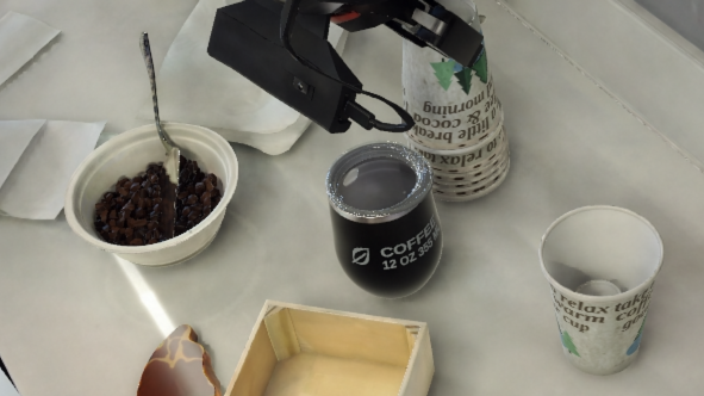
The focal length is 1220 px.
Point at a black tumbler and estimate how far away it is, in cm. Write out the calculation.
Pixel: (396, 174)
Edge pixels: (326, 178), (433, 178)
Size in pixels = 433 - 326 = 107 px
Real size ≈ 8.5 cm
Distance = focal length · real size / size in pixels = 1220 · 8.5 / 107 = 96.9 cm
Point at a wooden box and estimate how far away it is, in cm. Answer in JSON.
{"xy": [317, 382], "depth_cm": 97.2}
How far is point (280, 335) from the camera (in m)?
0.968
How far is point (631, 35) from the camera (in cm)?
106.7
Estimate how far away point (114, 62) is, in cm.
126.8
